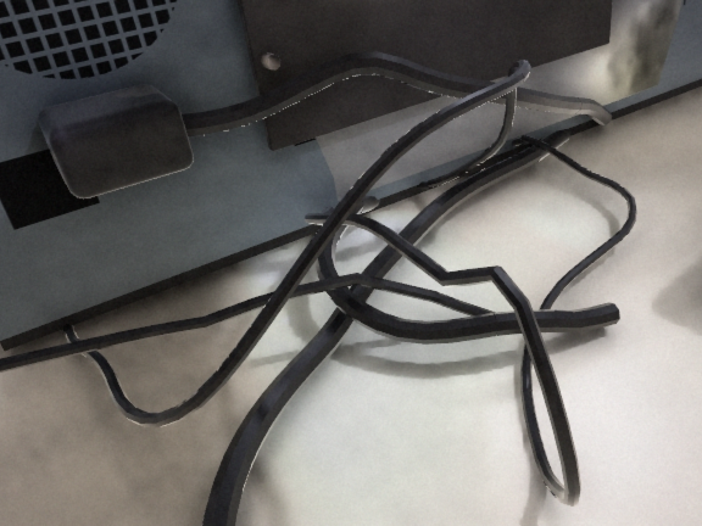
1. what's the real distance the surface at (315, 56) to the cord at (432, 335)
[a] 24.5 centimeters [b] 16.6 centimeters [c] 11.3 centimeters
c
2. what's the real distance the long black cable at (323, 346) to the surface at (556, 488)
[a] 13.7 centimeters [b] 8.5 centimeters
b
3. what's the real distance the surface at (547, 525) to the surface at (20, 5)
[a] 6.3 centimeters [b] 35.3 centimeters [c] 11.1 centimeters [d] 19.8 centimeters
d
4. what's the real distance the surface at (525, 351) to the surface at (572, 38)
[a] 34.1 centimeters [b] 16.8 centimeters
b
